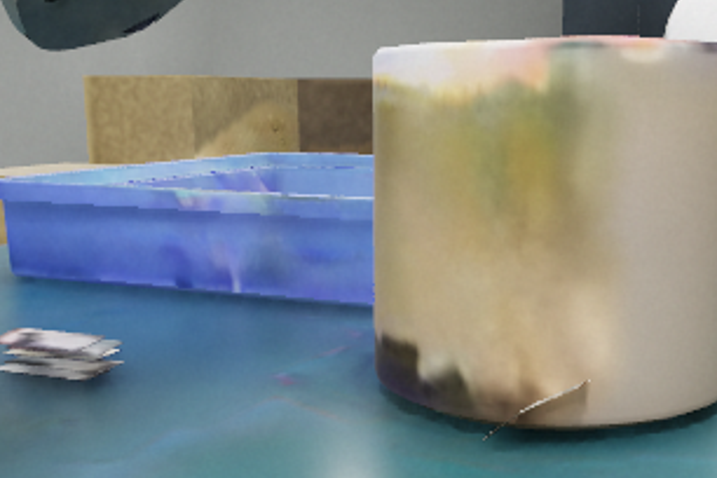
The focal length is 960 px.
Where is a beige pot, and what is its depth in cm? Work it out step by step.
Pixel: (570, 205)
Opposite edges: (564, 37), (564, 428)
Span in the image = 428 − 37 = 391 px
Real span ≈ 9.3 cm
Depth = focal length × real span / span in the image = 960 × 9.3 / 391 = 22.8 cm
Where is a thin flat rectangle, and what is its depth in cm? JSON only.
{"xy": [45, 338], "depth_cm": 28.6}
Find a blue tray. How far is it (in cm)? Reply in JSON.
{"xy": [59, 228], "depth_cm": 42.8}
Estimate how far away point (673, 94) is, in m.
0.23
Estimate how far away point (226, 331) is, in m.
0.34
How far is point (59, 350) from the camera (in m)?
0.28
